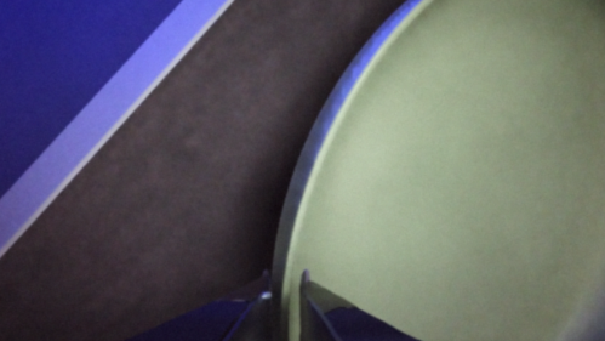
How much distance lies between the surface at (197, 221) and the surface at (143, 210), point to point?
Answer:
Best guess: 17mm.
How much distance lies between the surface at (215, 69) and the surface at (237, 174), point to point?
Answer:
Best guess: 32mm.
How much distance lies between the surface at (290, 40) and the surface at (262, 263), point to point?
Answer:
Best guess: 69mm.
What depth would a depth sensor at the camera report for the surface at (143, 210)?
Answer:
Somewhere near 206mm.
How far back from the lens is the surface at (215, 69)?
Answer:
Depth: 204mm.
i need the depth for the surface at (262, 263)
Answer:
That's 232mm.
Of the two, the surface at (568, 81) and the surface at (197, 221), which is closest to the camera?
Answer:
That's the surface at (197, 221).
